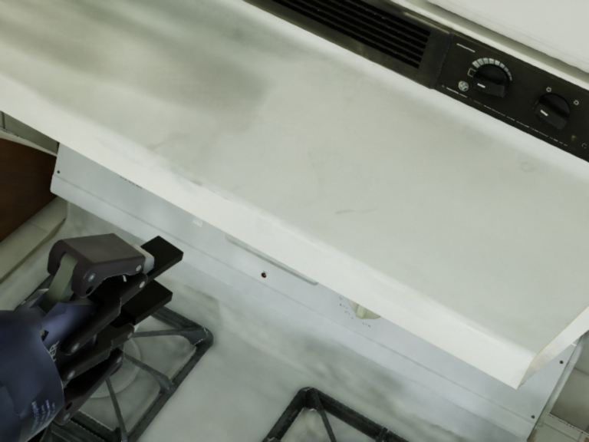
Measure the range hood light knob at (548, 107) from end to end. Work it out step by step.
Physical size: about 2.6 cm
Endpoints: (537, 100), (568, 120)
Size in the image = sqrt((568 - 537)^2 + (120 - 100)^2) = 37 px
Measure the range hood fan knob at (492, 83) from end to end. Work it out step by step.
Physical size: about 2.8 cm
Endpoints: (477, 69), (505, 94)
Size in the image = sqrt((505 - 477)^2 + (94 - 69)^2) = 38 px
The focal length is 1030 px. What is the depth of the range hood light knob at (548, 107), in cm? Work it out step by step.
Depth = focal length * physical size / size in the image = 1030 * 2.6 / 37 = 72.4 cm
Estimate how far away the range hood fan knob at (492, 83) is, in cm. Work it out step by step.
Depth = focal length * physical size / size in the image = 1030 * 2.8 / 38 = 75.9 cm
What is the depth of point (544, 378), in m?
1.271
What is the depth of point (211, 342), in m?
1.478
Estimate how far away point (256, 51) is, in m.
0.838
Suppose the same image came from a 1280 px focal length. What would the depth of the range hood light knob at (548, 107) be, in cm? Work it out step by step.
Depth = focal length * physical size / size in the image = 1280 * 2.6 / 37 = 89.9 cm
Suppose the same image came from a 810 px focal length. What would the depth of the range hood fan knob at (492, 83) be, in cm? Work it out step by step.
Depth = focal length * physical size / size in the image = 810 * 2.8 / 38 = 59.7 cm
